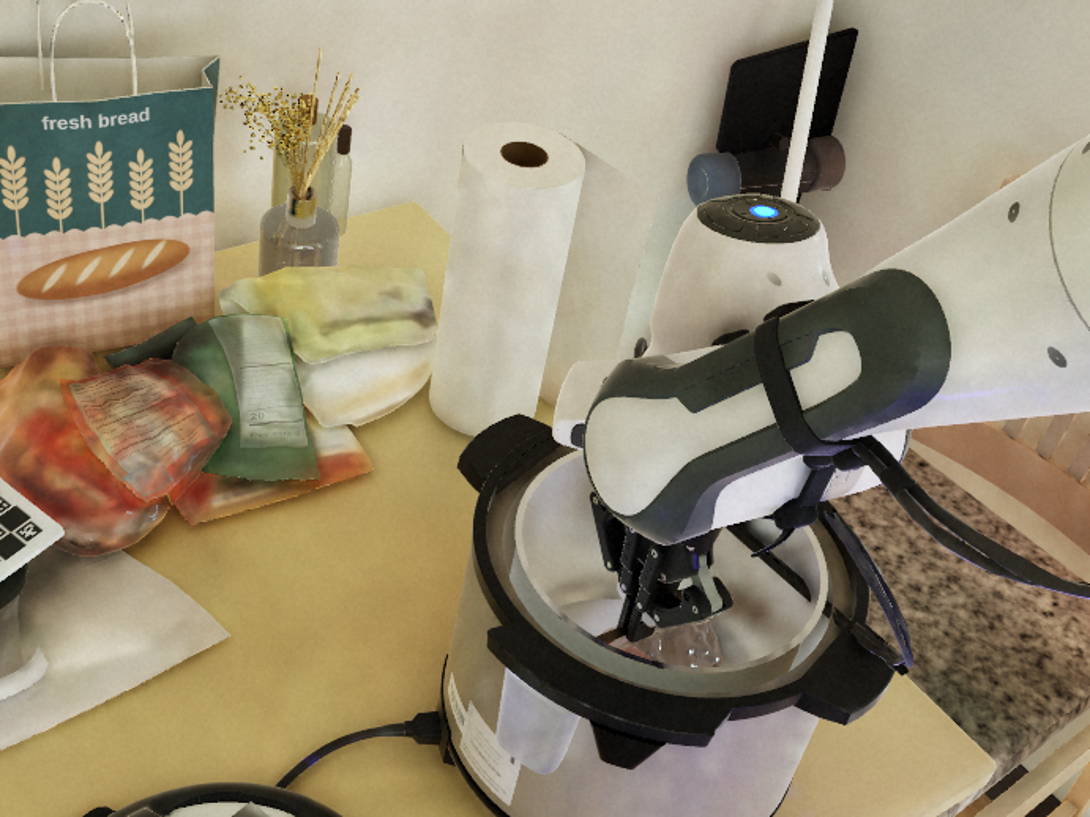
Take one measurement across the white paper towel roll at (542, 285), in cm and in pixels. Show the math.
Actual size ~ 16.4 cm
Edges: (446, 272), (630, 297)
Apparent size = sqrt((630 - 446)**2 + (297 - 272)**2) = 186 px
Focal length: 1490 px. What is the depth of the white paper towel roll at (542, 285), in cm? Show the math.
Distance = focal length * actual size / apparent size = 1490 * 16.4 / 186 = 131.4 cm
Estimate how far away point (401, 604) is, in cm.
124.3
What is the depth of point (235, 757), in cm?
110.9
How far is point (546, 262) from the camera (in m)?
1.278
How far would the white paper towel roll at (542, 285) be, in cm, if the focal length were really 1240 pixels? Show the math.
Distance = focal length * actual size / apparent size = 1240 * 16.4 / 186 = 109.3 cm
